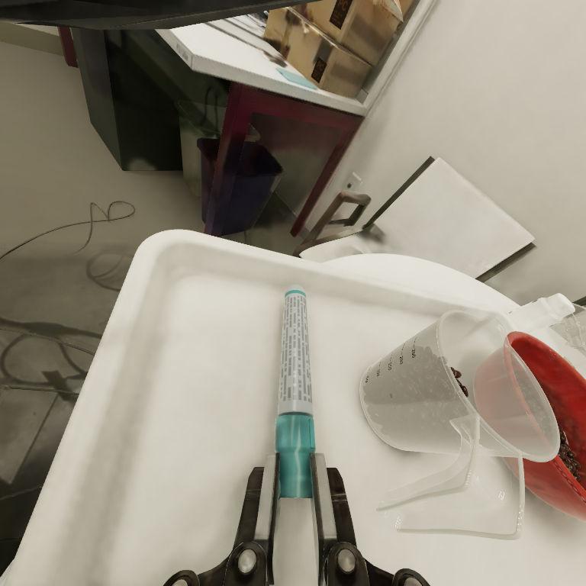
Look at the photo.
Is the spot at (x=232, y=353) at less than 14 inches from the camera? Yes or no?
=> yes
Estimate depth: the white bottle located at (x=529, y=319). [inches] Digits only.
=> 15
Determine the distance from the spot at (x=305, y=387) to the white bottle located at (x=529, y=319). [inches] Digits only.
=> 17
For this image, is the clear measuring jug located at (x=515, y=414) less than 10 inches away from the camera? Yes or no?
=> yes
